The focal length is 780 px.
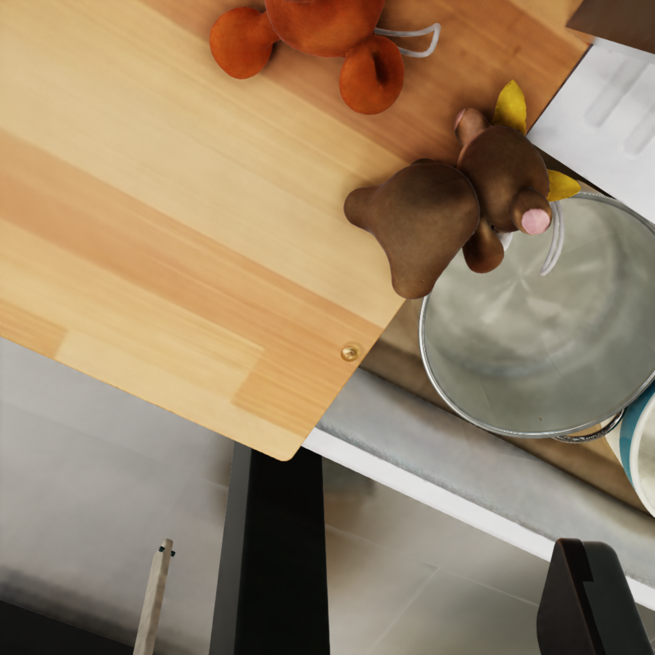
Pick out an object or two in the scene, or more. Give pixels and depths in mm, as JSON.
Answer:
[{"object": "brown plushy", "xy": [490, 162], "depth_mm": 240}, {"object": "orange plushy", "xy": [233, 53], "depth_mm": 237}]

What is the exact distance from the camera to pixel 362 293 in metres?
0.29

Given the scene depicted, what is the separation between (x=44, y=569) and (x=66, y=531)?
85 mm

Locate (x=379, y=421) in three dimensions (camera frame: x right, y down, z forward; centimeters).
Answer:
(2.5, 4.6, 37.8)

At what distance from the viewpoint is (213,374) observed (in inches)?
12.19

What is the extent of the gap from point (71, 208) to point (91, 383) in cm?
74.9

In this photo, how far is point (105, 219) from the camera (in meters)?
0.28

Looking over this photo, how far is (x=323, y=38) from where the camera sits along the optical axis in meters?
0.22

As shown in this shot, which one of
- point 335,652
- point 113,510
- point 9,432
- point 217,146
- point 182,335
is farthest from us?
point 335,652

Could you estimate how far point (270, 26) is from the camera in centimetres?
23.4

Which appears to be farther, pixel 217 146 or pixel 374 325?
pixel 374 325

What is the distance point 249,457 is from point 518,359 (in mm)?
353

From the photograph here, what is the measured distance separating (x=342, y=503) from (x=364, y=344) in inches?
32.48

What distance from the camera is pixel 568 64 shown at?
0.26m

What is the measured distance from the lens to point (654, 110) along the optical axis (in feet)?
0.87

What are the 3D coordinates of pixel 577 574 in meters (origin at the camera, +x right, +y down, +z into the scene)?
(0.032, 0.032, 0.099)

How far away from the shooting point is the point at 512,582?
3.878ft

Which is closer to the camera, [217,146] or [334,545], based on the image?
[217,146]
